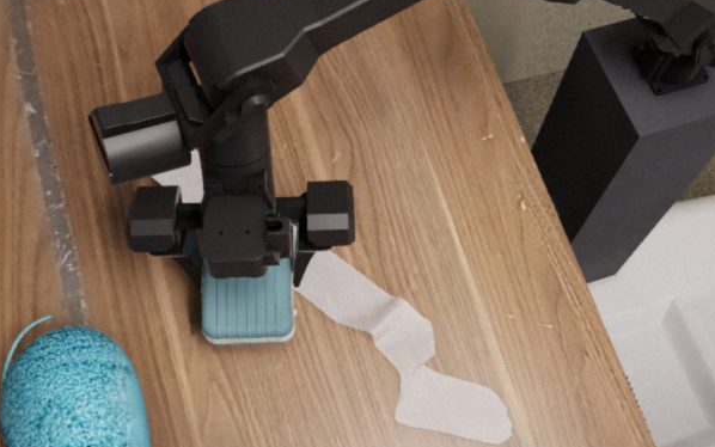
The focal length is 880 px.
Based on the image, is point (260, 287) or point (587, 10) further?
point (587, 10)

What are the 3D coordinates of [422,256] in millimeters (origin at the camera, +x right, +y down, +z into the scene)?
(62, 32, 847)

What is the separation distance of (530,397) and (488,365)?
0.046m

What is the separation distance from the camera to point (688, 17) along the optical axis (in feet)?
2.646

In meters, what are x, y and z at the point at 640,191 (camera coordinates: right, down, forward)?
(0.342, -0.038, 1.071)

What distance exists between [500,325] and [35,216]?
1.491 feet

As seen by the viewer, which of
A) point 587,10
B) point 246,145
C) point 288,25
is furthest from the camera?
point 587,10

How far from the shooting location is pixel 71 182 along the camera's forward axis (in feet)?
2.842

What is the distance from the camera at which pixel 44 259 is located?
831mm

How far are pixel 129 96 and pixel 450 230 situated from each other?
1.168ft

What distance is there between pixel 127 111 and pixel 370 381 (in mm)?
330

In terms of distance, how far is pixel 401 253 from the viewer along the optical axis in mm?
847

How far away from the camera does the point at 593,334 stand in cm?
82.1

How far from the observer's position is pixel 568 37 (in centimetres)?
185.6

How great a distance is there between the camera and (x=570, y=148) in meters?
1.083

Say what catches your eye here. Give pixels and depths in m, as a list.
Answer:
- white bandage [409,334]: 0.810 m

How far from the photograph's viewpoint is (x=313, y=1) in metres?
0.597

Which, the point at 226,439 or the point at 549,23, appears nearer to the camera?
the point at 226,439
